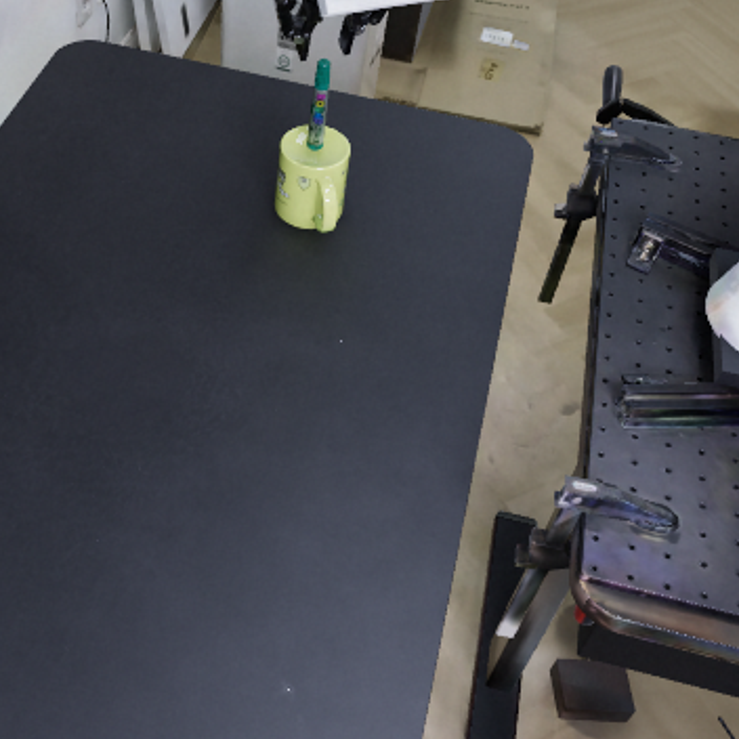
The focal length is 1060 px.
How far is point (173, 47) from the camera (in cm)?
275.6
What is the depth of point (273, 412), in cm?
111.8
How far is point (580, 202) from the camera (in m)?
1.296
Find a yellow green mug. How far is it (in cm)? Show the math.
Location: (301, 173)
Opposite edges: (277, 173), (345, 182)
Size in the image = √((345 − 277)² + (182 − 173)²) = 69 px
True size ≈ 8.3 cm
Depth = focal length × true size / size in the image = 1060 × 8.3 / 69 = 127.5 cm
